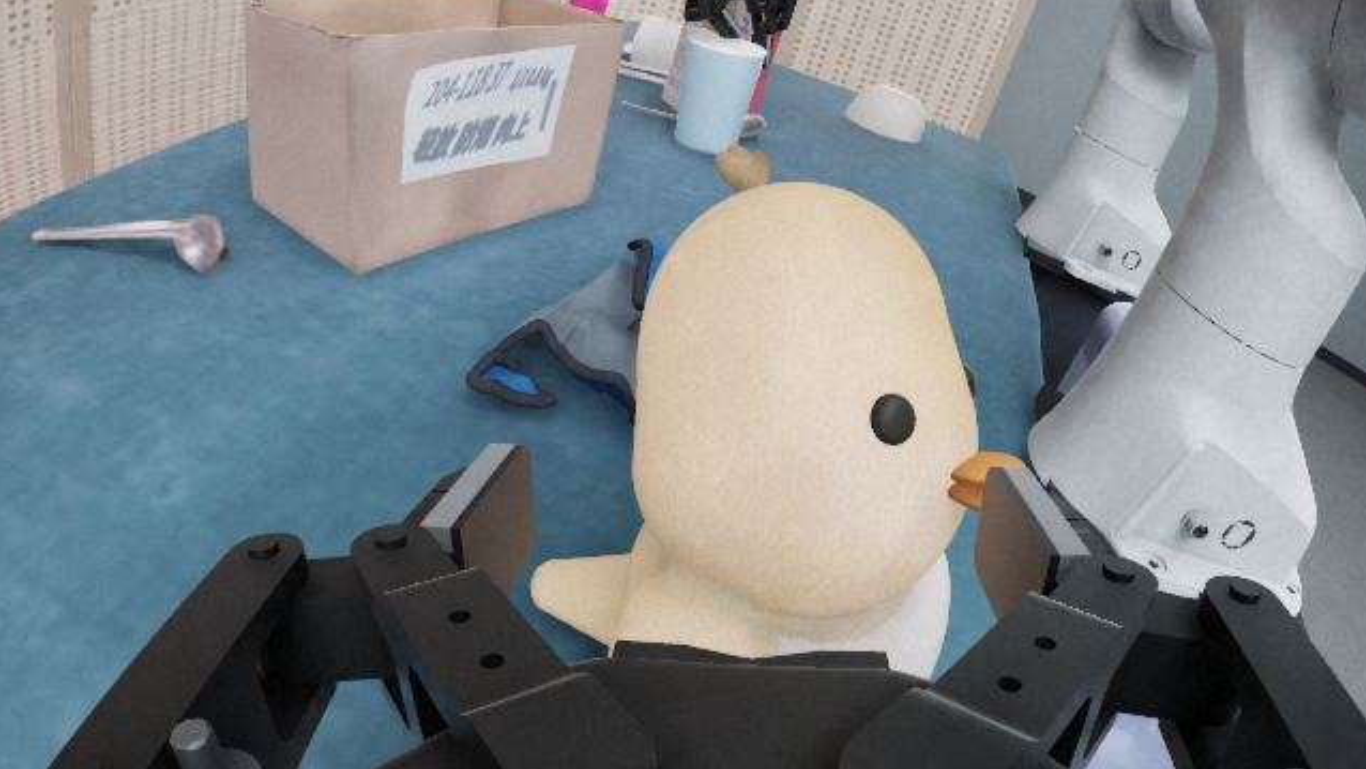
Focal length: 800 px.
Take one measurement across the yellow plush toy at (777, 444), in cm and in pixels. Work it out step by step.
Actual size ≈ 8.3 cm
Edges: (638, 382), (959, 526)
Size in the image = √((959 − 638)² + (526 − 382)²) = 352 px
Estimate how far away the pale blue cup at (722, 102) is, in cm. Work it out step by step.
Actual size ≈ 6.8 cm
Edges: (680, 93), (747, 108)
Size in the image = √((747 − 680)² + (108 − 93)²) = 69 px
Depth = focal length × actual size / size in the image = 800 × 6.8 / 69 = 78.8 cm
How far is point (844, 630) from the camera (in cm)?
19.7
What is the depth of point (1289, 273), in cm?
33.7
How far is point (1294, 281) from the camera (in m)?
0.337
